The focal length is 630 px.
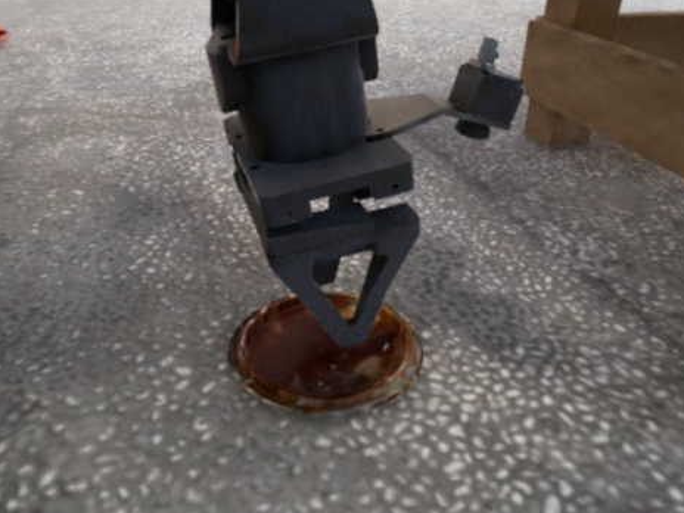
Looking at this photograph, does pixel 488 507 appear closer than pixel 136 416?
Yes

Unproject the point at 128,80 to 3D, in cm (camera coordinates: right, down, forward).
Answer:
(-27.2, -22.5, 80.9)

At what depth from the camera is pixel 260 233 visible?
0.271 meters

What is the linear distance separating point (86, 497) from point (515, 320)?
0.249 m

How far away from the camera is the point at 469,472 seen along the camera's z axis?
0.281 m

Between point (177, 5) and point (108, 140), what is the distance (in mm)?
719

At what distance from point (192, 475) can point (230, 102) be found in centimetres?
16.1

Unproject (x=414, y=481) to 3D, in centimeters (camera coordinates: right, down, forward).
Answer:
(3.2, 9.9, 27.7)

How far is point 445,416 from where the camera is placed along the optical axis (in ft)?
1.020

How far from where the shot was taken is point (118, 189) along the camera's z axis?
0.528 m

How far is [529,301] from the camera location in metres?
0.400

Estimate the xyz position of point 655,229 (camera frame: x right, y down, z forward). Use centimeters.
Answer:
(24.5, -2.1, 49.0)

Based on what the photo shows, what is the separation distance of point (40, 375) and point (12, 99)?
1.691ft

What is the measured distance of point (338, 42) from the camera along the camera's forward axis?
23.9 centimetres

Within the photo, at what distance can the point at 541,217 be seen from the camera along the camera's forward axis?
505mm

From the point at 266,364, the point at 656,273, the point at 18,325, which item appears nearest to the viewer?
the point at 266,364

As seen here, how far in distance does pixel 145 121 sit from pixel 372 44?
475 mm

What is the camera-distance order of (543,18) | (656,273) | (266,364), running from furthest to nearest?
(543,18) → (656,273) → (266,364)

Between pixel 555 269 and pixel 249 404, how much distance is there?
237mm

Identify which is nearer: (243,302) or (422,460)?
(422,460)

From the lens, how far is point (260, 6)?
0.721ft

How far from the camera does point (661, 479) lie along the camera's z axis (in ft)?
0.916

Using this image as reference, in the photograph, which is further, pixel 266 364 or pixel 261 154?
pixel 266 364
